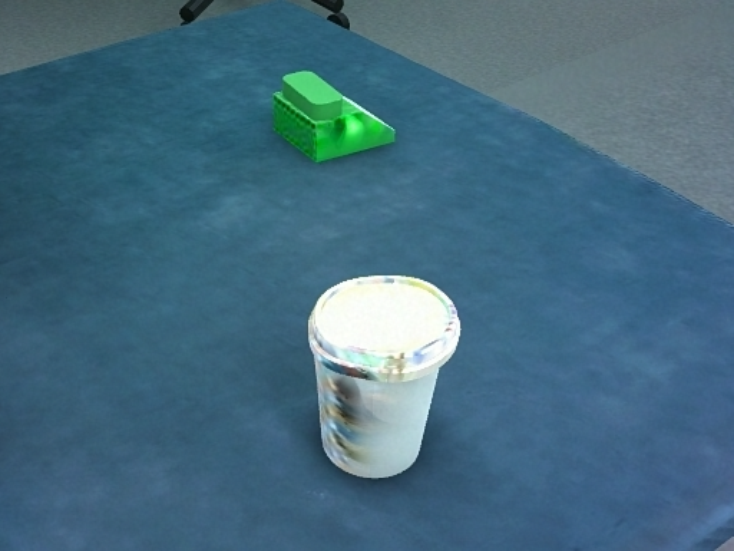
In this picture, how far from the camera is the green block at (333, 122) (cm)?
Answer: 91.4 cm
Does the point at (291, 134) or the white paper cup at (374, 438) sit farther from the camera?
Answer: the point at (291, 134)
How far into the scene is the point at (386, 347), counting from the camera (cm)?
Answer: 58.9 cm
Can you tell how far the point at (410, 307) is from the camera (cm)?
Answer: 61.7 cm
How far is it from the white paper cup at (374, 438) over to the green block at (333, 122) (cm)?
Answer: 36.2 cm
The point at (386, 323) is how far from the point at (386, 347) (cm)?
Answer: 2.0 cm
depth of the point at (318, 337)
Measure in cm.
Answer: 59.5 cm
